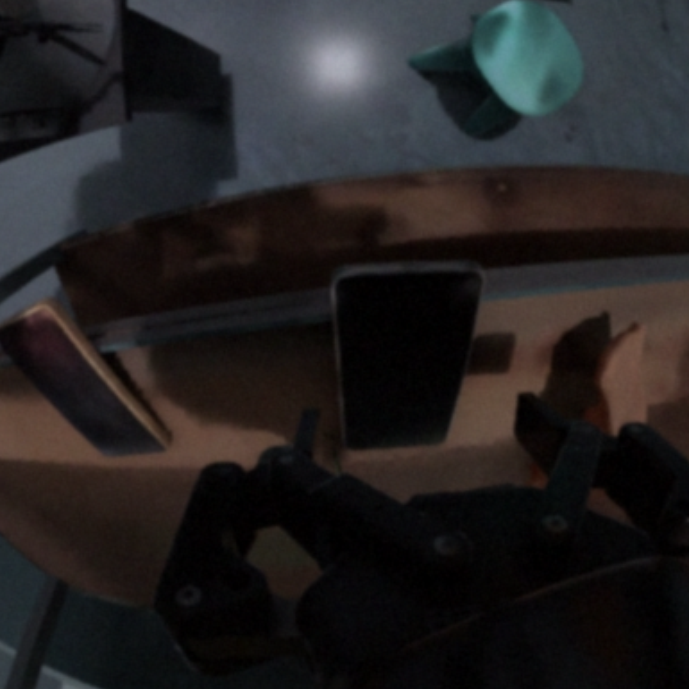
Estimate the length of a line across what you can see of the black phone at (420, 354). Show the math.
Physical span ≈ 7.3 cm
Endpoints: (336, 358), (470, 352)
Span in pixels = √((470 - 336)² + (358 - 352)²) = 134 px
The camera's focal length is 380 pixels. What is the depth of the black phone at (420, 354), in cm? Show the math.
Depth = focal length × physical span / span in pixels = 380 × 7.3 / 134 = 20.7 cm
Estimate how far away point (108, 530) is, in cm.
37.0
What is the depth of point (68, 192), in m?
0.749
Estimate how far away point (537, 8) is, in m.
0.348
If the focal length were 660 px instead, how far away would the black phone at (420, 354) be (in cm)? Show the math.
Depth = focal length × physical span / span in pixels = 660 × 7.3 / 134 = 36.0 cm
